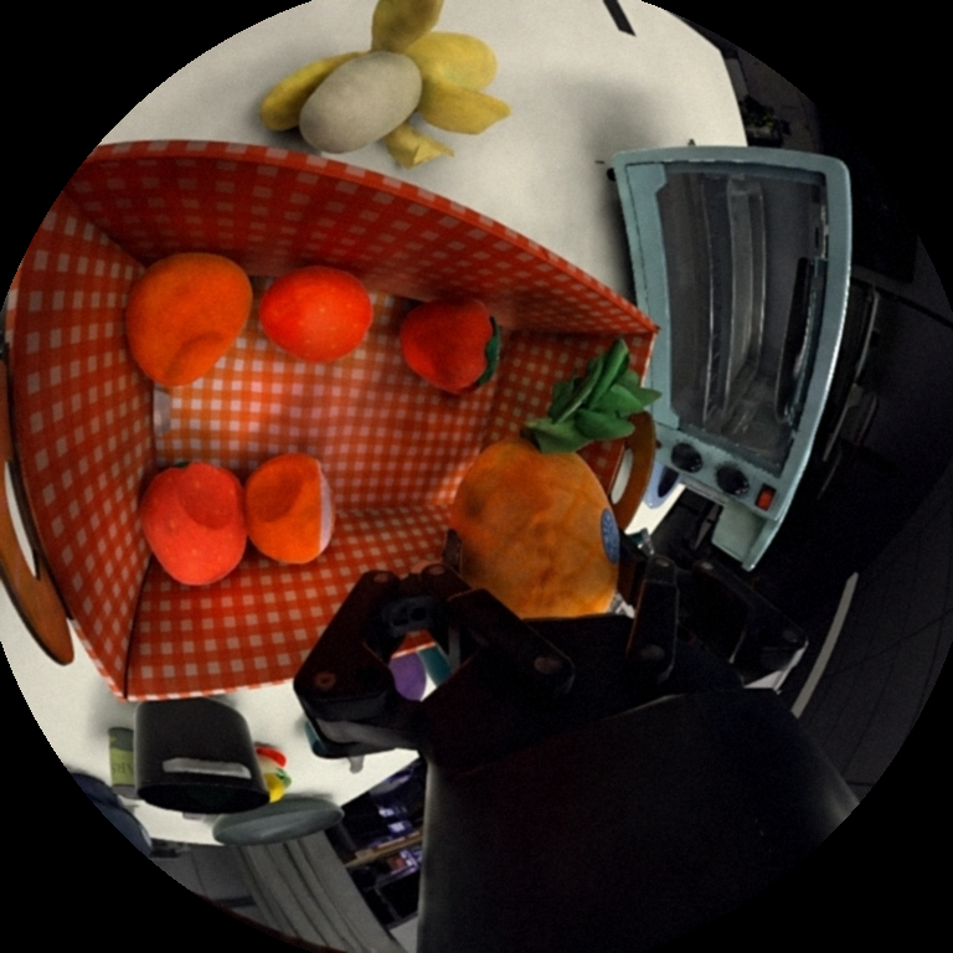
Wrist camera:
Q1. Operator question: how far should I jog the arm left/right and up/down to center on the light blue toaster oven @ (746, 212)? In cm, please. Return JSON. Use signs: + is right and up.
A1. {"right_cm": 14.6, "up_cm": 20.6}

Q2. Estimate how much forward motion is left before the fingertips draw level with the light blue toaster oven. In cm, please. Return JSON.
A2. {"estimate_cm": 1.2}

